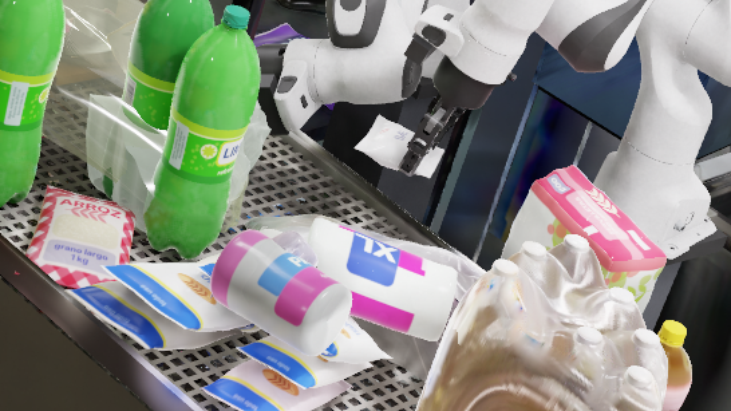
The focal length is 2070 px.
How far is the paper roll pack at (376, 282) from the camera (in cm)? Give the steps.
Real size ≈ 22.7 cm
Opposite edges: (275, 243), (449, 310)
Size in the image = √((449 − 275)² + (310 − 243)²) = 186 px
Depth = focal length × real size / size in the image = 2070 × 22.7 / 186 = 252.6 cm
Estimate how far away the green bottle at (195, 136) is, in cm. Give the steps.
Real size ≈ 9.2 cm
Opposite edges: (167, 129), (239, 149)
Size in the image = √((239 − 167)² + (149 − 129)²) = 75 px
Depth = focal length × real size / size in the image = 2070 × 9.2 / 75 = 253.9 cm
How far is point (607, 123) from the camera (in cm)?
403.2
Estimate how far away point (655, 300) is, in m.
3.16
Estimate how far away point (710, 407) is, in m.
3.70
